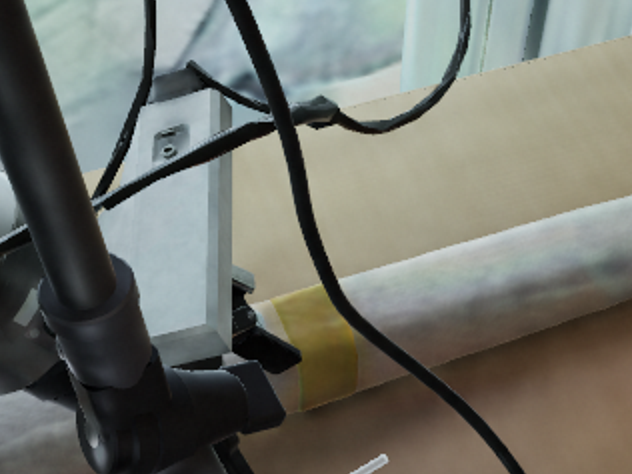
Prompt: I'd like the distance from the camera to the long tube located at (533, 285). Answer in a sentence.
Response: That's 33.0 inches.

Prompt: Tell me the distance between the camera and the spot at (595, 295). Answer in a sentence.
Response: Its depth is about 34.0 inches.

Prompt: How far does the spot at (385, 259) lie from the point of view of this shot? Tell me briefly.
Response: Close to 35.8 inches.

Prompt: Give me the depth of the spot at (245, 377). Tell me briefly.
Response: Around 16.6 inches.

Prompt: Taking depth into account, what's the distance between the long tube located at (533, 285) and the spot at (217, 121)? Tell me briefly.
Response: Roughly 13.4 inches.

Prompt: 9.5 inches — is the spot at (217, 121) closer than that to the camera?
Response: no

